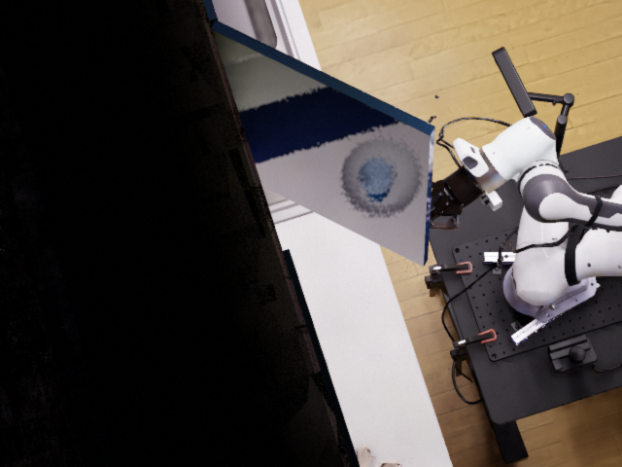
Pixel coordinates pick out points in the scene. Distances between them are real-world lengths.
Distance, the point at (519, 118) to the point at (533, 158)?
About 1.78m.
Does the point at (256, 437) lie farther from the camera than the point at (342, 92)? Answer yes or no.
No.
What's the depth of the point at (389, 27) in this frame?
About 5.72m.
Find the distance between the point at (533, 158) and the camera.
About 3.85m.
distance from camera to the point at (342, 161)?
About 3.61m.
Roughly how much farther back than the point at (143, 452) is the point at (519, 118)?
About 2.53m.
